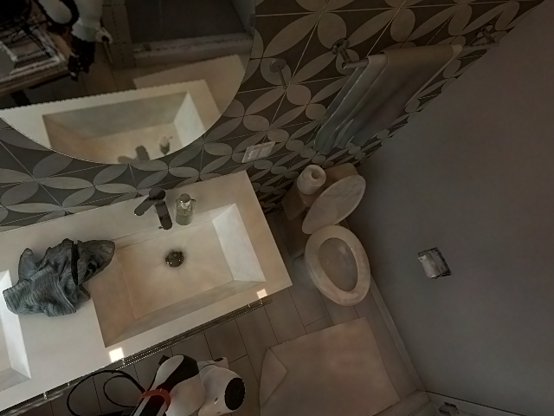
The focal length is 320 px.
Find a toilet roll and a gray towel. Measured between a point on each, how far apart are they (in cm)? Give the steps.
Toilet roll: at (309, 185), depth ≈ 151.1 cm
Gray towel: at (41, 289), depth ≈ 91.2 cm
Gap in the image plane ≈ 89.7 cm
Depth gap = 151.1 − 91.2 = 59.9 cm
Total distance = √(gap in the image plane² + depth gap²) = √(89.7² + 59.9²) = 107.9 cm
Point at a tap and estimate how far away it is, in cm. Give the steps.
Location: (163, 218)
Edges: (159, 204), (166, 229)
Span in pixels = √((166 − 159)² + (229 − 204)²) = 26 px
Physical span ≈ 8.8 cm
Depth = focal length × physical span / span in pixels = 320 × 8.8 / 26 = 108.3 cm
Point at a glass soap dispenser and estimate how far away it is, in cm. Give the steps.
Location: (183, 206)
Edges: (174, 208), (194, 210)
Span in pixels = √((194 − 174)² + (210 − 208)²) = 20 px
Physical span ≈ 6.8 cm
Depth = focal length × physical span / span in pixels = 320 × 6.8 / 20 = 108.8 cm
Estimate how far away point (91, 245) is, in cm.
101.6
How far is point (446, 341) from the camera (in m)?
1.785
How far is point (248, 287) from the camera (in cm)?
118.5
